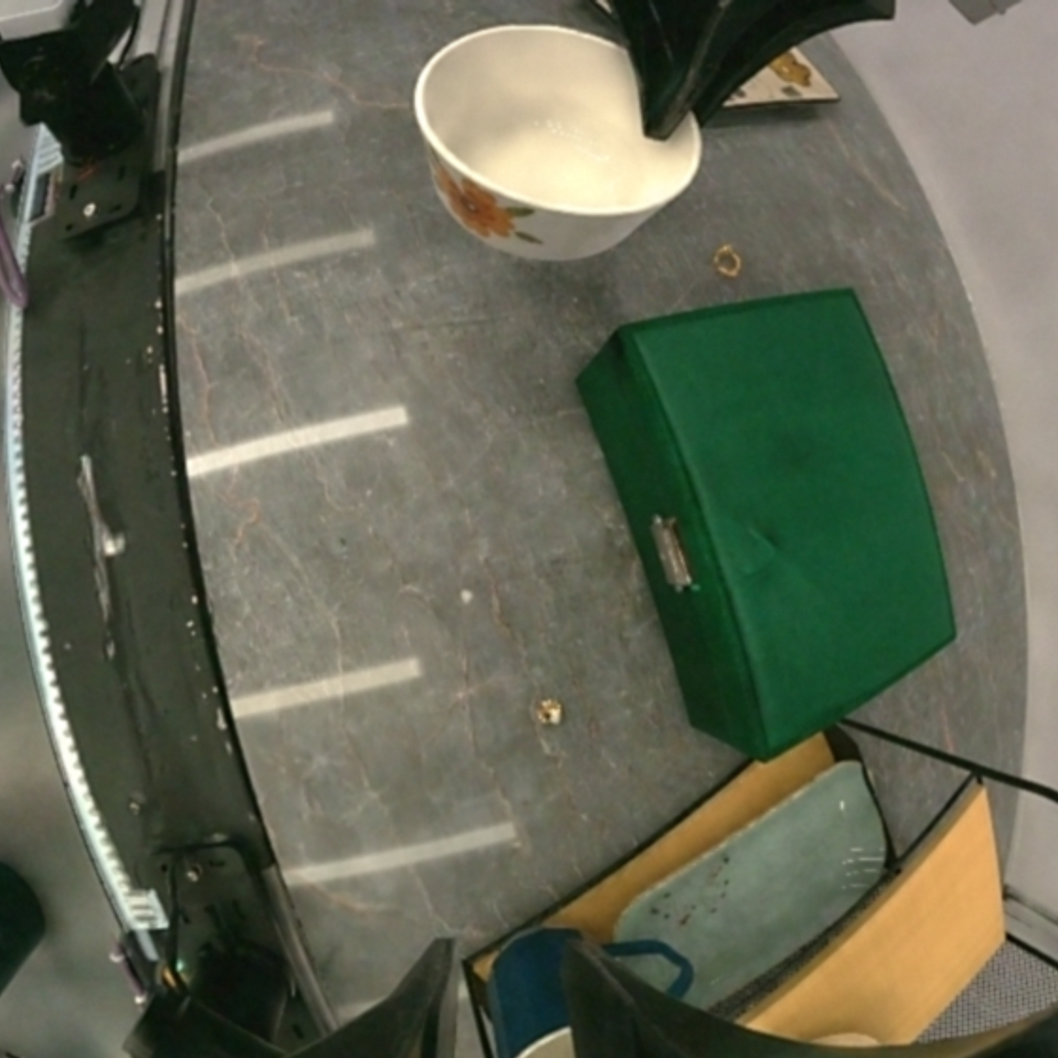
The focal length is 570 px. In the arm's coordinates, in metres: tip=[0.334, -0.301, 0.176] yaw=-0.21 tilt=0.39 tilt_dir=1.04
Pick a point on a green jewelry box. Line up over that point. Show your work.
Green jewelry box: at (768, 432)
Going straight down, the gripper lands at: (447, 706)
Gap right in the image ≈ 0.152 m
Gap up in the image ≈ 0.148 m
Image right, in the arm's axes = (cos(yaw), sin(yaw)) = (cos(-0.21), sin(-0.21)) = (0.978, -0.208)
Image up, in the arm's axes = (-sin(yaw), cos(yaw)) = (0.208, 0.978)
Move = gap right * image right + gap up * image up = 0.152 * (0.978, -0.208) + 0.148 * (0.208, 0.978) = (0.179, 0.113) m
New position = tip + move = (0.334, -0.301) + (0.179, 0.113) = (0.513, -0.188) m
Length of the move = sqrt(0.179^2 + 0.113^2) = 0.212 m
Already lined up (within 0.02 m)? 0.212 >= 0.02, so no
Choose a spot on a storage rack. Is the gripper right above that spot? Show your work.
Storage rack: at (915, 949)
Going straight down, the gripper lands at: (447, 706)
Gap right in the image ≈ 0.222 m
Gap up in the image ≈ -0.110 m
Image right, in the arm's axes = (cos(yaw), sin(yaw)) = (cos(-0.21), sin(-0.21)) = (0.978, -0.208)
Image up, in the arm's axes = (-sin(yaw), cos(yaw)) = (0.208, 0.978)
Move = gap right * image right + gap up * image up = 0.222 * (0.978, -0.208) + (-0.110) * (0.208, 0.978) = (0.194, -0.154) m
New position = tip + move = (0.334, -0.301) + (0.194, -0.154) = (0.528, -0.455) m
Length of the move = sqrt(0.194^2 + (-0.154)^2) = 0.248 m
Lined up (within 0.02 m)? 0.248 >= 0.02, so no
